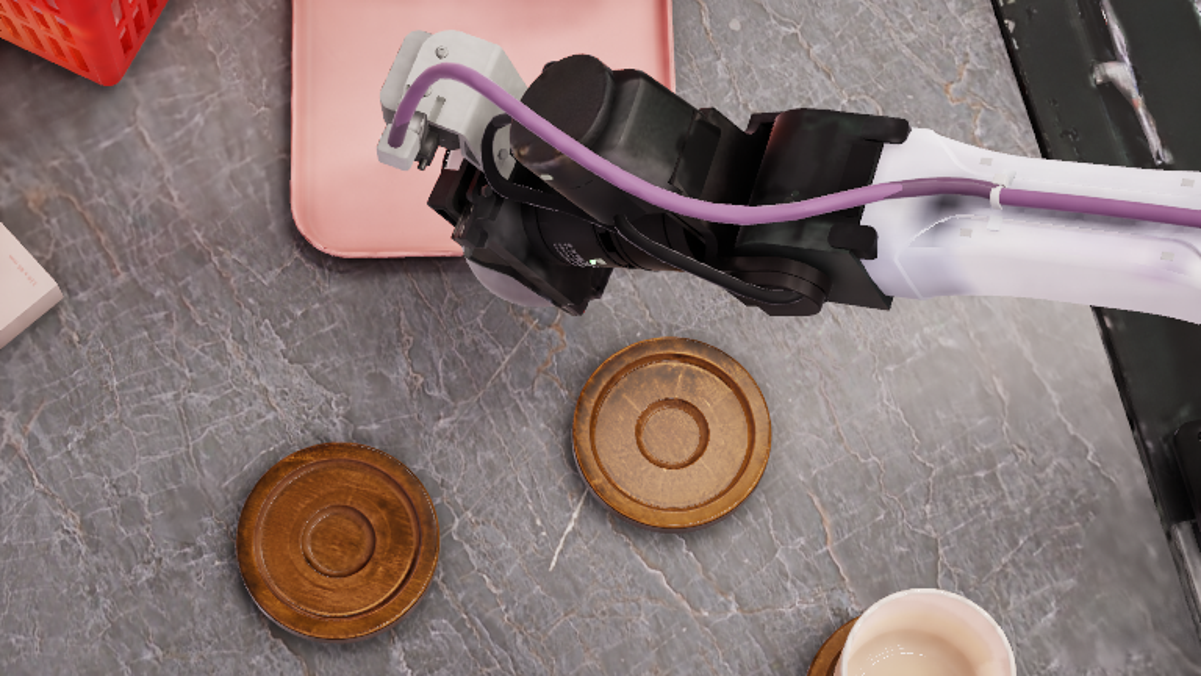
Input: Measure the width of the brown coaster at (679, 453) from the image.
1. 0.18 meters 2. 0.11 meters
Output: 2.
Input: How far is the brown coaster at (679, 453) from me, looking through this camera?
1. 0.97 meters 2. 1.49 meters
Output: 2.
